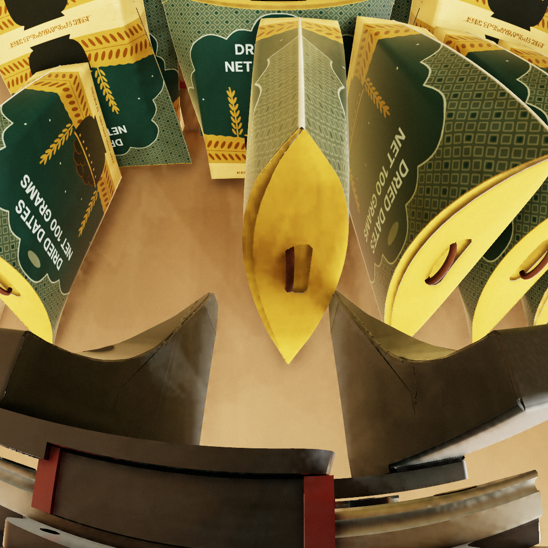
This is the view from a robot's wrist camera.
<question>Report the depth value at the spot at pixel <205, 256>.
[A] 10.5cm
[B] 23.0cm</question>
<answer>[B]</answer>
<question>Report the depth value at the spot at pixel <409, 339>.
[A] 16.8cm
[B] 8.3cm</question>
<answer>[B]</answer>
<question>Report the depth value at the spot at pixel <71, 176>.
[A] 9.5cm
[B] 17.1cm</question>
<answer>[B]</answer>
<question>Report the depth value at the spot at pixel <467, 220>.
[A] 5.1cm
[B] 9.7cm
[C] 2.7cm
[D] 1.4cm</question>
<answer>[B]</answer>
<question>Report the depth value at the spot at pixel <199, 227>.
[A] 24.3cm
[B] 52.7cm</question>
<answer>[A]</answer>
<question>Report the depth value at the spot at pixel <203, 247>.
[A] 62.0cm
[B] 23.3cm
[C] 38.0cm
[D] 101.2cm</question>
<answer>[B]</answer>
